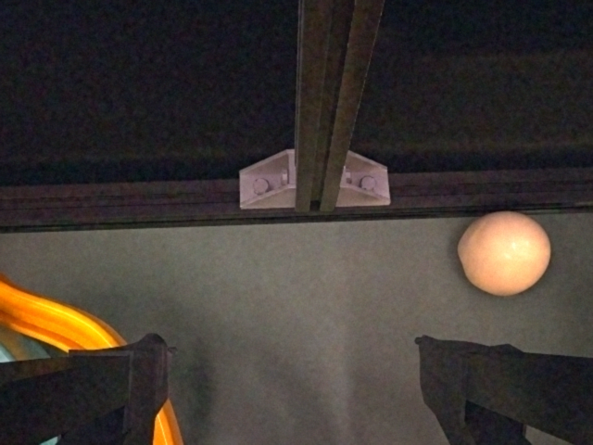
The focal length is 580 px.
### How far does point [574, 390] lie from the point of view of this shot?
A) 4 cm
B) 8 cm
B

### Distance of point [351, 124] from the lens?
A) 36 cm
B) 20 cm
B

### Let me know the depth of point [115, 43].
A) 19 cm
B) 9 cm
A

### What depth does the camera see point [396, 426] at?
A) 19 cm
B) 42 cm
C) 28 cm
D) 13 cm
C

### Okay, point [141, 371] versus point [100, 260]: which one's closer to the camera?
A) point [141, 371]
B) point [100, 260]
A

